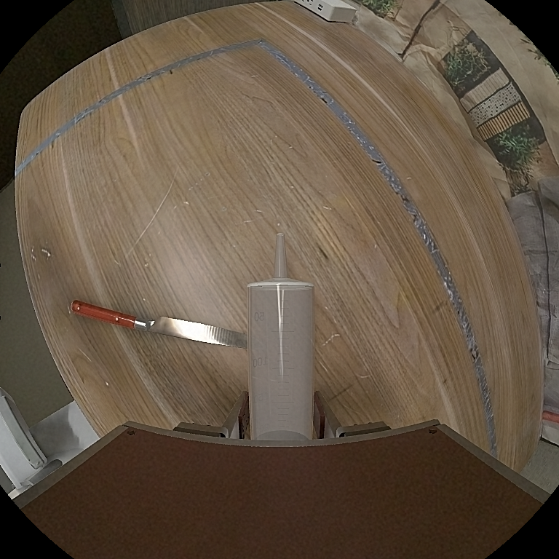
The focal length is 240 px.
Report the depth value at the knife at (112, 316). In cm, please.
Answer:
19.0 cm
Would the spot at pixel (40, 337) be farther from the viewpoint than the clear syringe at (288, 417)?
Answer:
Yep
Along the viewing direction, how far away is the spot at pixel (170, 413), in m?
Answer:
0.199 m
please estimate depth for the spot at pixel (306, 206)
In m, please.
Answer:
0.238 m
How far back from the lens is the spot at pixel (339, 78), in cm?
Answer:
26.8 cm
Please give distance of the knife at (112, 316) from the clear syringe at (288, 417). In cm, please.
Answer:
18.3 cm
